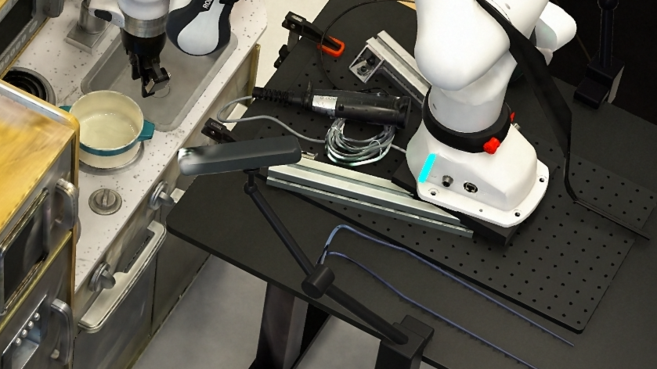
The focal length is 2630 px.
Estimate how far from the lens the black cylinder near (359,106) is. (Unit: feet) Answer in a sentence.

I'd say 13.6 ft.

What's the z-distance of the spot at (405,311) from the camera, in feet? Tell me briefly.

Looks like 13.1 ft.

Taking 20 ft as the threshold, is the grey cable near (341,156) beyond it from the camera? Answer yes or no.

no

Which is more close to camera, the spot at (359,344) or the spot at (303,175)? Answer in a sentence.

The spot at (303,175) is closer.

I'd like the distance from the camera to the spot at (595,302). (Unit: feet) Answer in a sentence.

It's about 13.2 ft away.

Give me the range from the camera to the spot at (88,330). (Unit: feet) Tell me briefly.

14.1 ft, roughly.

